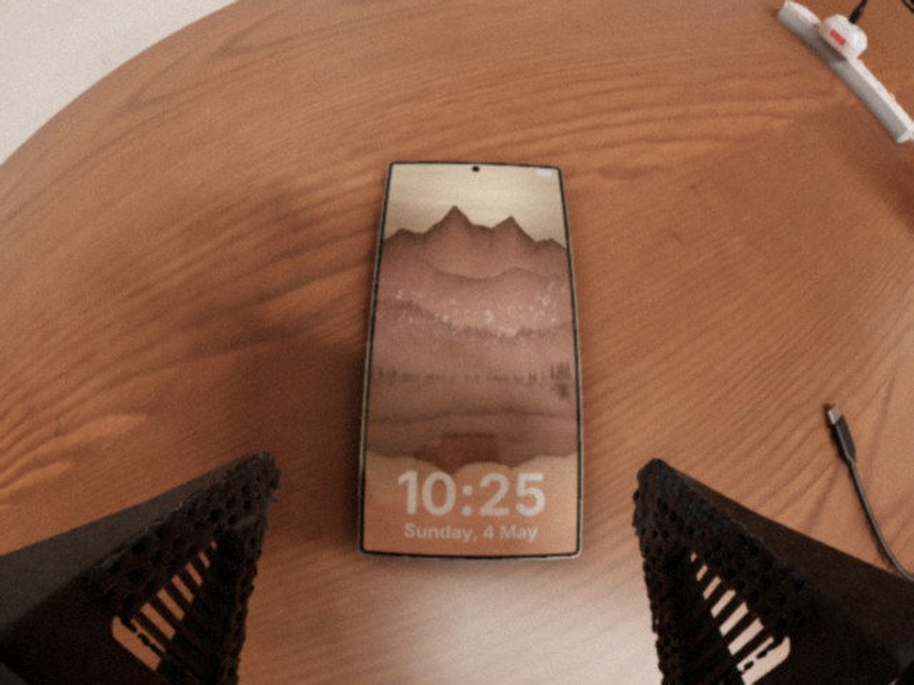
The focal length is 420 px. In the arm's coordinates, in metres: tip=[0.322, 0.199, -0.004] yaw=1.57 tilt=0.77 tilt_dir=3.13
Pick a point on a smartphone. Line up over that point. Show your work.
Smartphone: pixel (454, 463)
Where the gripper would land: (454, 477)
Error right in the image ≈ 0.000 m
Error up in the image ≈ 0.005 m
Image right, in the arm's axes = (cos(yaw), sin(yaw)) = (cos(1.57), sin(1.57)) = (0.001, 1.000)
Image up, in the arm's axes = (-sin(yaw), cos(yaw)) = (-1.000, 0.001)
Move = error right × image right + error up × image up = 0.000 × (0.001, 1.000) + 0.005 × (-1.000, 0.001) = (-0.005, 0.000) m
Goal = tip + move = (0.322, 0.199) + (-0.005, 0.000) = (0.317, 0.199) m
Length of the move = √((-0.005)² + 0.000²) = 0.005 m
Lined up to begin with (within 0.02 m)? 0.005 < 0.02, so yes
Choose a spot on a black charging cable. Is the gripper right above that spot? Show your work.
Black charging cable: pixel (861, 491)
Where the gripper would land: (454, 477)
Error right in the image ≈ 0.210 m
Error up in the image ≈ -0.027 m
Image right, in the arm's axes = (cos(yaw), sin(yaw)) = (cos(1.57), sin(1.57)) = (0.001, 1.000)
Image up, in the arm's axes = (-sin(yaw), cos(yaw)) = (-1.000, 0.001)
Move = error right × image right + error up × image up = 0.210 × (0.001, 1.000) + (-0.027) × (-1.000, 0.001) = (0.027, 0.210) m
Goal = tip + move = (0.322, 0.199) + (0.027, 0.210) = (0.349, 0.409) m
Length of the move = √(0.027² + 0.210²) = 0.212 m
Lined up (within 0.02 m)? 0.212 ≥ 0.02, so no
